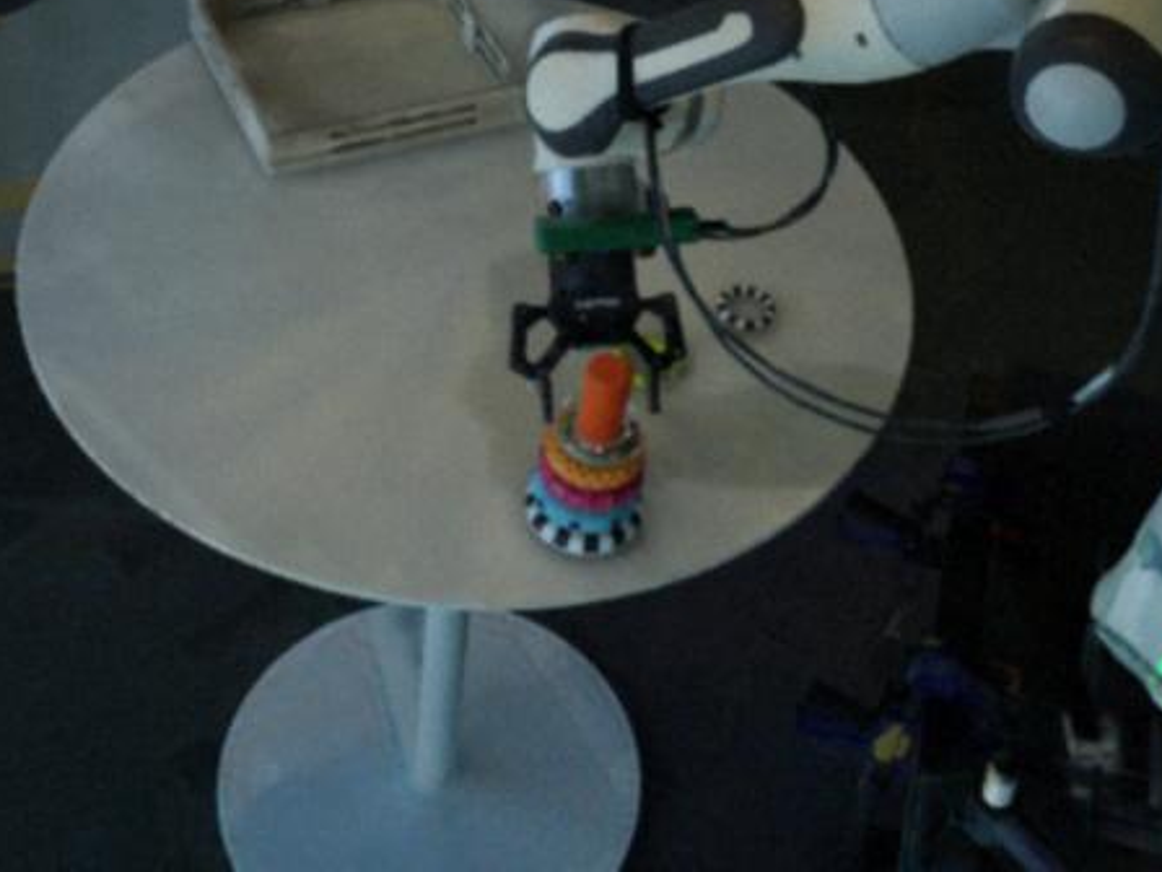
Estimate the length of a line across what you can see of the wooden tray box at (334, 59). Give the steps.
Actual size ≈ 31.0 cm
Opposite edges: (220, 85), (489, 26)
Size in pixels = sqrt((489 - 220)^2 + (85 - 26)^2) = 275 px
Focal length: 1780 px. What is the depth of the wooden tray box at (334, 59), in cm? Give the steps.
Depth = focal length * actual size / size in pixels = 1780 * 31.0 / 275 = 200.7 cm
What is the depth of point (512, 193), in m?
1.921
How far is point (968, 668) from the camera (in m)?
1.576
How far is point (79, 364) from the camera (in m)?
1.661
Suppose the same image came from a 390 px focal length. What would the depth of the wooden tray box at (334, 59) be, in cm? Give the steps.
Depth = focal length * actual size / size in pixels = 390 * 31.0 / 275 = 44.0 cm
